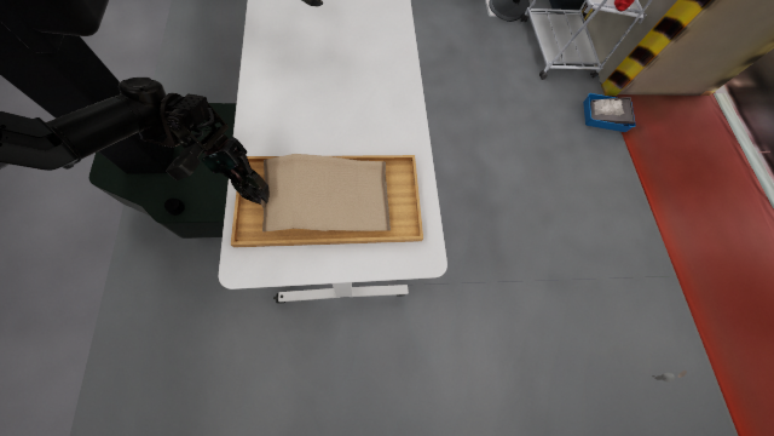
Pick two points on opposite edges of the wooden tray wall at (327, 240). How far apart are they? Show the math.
Physical span: about 49.1 cm
Endpoints: (231, 244), (420, 238)
Span in the image = sqrt((420 - 231)^2 + (244 - 238)^2) = 189 px
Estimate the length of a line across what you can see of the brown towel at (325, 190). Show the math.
Physical span: about 20.6 cm
Endpoints: (325, 156), (326, 231)
Span in the image = sqrt((326 - 325)^2 + (231 - 156)^2) = 75 px
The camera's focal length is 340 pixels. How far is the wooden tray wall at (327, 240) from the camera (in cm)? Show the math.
Depth = focal length * physical span / span in the image = 340 * 49.1 / 189 = 88.3 cm
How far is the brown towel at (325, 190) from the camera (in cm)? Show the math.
Depth = focal length * physical span / span in the image = 340 * 20.6 / 75 = 93.4 cm
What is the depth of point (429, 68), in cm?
223.7
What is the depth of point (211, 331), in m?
1.53
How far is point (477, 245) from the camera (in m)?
1.80
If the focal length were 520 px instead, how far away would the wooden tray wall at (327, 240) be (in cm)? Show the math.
Depth = focal length * physical span / span in the image = 520 * 49.1 / 189 = 135.1 cm
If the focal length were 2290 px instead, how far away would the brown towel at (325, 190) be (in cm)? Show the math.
Depth = focal length * physical span / span in the image = 2290 * 20.6 / 75 = 629.0 cm
